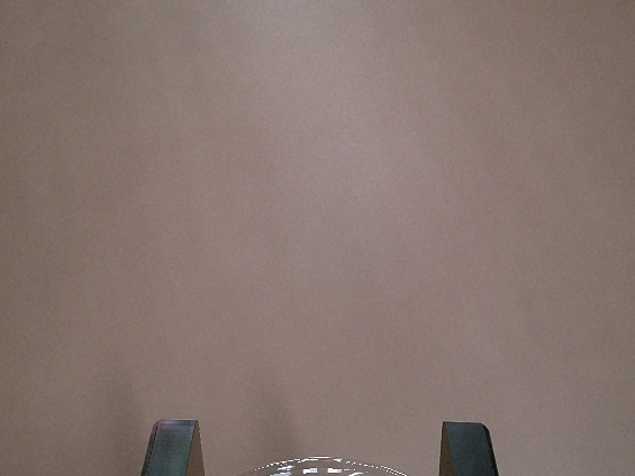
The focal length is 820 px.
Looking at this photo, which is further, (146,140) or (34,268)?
(146,140)

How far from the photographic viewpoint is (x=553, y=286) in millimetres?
297

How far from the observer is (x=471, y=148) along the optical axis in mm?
327

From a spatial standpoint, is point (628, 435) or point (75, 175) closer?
point (628, 435)

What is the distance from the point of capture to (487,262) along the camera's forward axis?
30.3 centimetres

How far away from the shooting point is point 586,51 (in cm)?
34.8

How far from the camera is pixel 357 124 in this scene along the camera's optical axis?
335 millimetres

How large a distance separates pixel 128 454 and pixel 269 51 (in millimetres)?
177

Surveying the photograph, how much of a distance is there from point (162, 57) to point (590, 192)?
186mm

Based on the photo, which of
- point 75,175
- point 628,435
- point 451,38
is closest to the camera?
point 628,435

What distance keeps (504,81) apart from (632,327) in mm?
116

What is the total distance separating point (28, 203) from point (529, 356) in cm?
19.8

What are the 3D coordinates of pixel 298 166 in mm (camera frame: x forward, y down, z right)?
(326, -28, -8)

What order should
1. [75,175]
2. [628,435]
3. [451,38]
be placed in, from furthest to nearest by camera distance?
[451,38], [75,175], [628,435]

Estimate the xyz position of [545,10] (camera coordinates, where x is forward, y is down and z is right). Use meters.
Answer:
(0.360, -0.100, 0.100)

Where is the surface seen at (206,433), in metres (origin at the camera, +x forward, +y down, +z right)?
(0.277, 0.066, -0.037)

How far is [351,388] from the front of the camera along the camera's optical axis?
0.282 metres

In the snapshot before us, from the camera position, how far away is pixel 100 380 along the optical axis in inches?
11.29

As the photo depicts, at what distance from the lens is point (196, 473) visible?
13.7 centimetres

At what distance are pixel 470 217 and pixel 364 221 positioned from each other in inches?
1.59

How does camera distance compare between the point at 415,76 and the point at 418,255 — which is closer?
the point at 418,255

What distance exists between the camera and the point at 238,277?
304 millimetres
